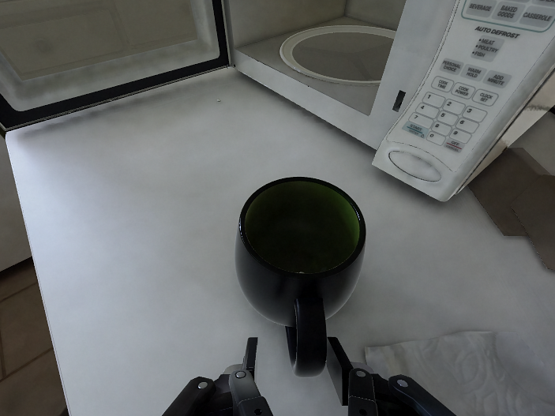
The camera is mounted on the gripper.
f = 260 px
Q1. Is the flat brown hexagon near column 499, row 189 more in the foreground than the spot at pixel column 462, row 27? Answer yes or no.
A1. no

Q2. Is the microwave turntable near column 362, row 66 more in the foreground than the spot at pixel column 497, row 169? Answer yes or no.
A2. no

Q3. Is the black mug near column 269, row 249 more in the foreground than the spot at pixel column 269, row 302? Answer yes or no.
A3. no

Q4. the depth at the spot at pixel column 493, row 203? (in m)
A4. 0.338m

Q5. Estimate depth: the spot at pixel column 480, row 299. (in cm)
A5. 25.7cm

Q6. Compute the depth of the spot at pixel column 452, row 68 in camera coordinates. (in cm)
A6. 23.7cm

